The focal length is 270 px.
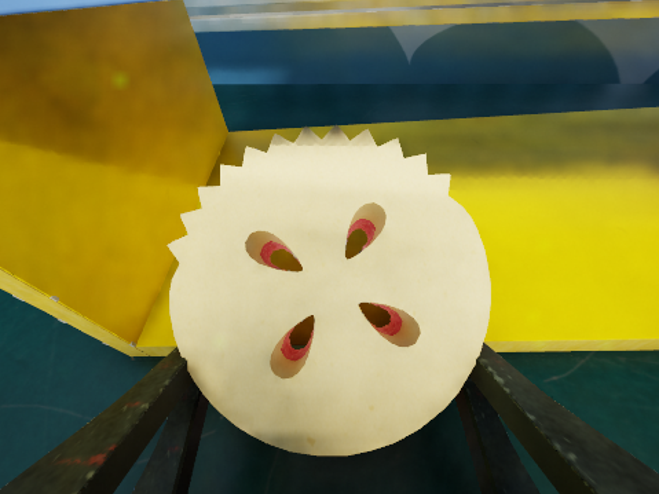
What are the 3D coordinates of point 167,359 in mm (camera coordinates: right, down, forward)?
(-48, 33, 79)

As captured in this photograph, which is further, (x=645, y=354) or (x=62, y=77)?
(x=645, y=354)

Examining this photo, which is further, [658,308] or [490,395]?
[658,308]

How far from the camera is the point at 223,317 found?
0.081 metres

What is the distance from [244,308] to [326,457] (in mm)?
75

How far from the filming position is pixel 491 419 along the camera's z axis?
0.084 m

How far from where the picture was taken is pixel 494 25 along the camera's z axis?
29.2cm

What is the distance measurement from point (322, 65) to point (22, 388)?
39.2 centimetres

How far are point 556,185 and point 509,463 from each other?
17.5 cm

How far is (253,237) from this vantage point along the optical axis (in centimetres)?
8.9

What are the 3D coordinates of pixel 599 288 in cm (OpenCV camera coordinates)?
(12.9, 2.0, 13.5)

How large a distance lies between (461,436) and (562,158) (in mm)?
199

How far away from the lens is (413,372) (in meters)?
0.079

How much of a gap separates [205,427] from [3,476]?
8.2cm

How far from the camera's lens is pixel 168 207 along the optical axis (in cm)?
15.5

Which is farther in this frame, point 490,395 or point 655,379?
point 655,379

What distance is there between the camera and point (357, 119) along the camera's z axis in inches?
11.06

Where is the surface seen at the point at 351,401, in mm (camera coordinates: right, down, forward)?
(6, 44, 78)

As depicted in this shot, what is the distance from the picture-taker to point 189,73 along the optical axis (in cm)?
18.3

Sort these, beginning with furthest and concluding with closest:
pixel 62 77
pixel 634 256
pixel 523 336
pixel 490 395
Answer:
1. pixel 634 256
2. pixel 523 336
3. pixel 62 77
4. pixel 490 395

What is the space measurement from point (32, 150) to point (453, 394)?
149 millimetres

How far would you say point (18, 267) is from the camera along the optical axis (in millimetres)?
80

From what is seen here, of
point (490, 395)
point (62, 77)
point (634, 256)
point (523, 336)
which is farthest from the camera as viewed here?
point (634, 256)
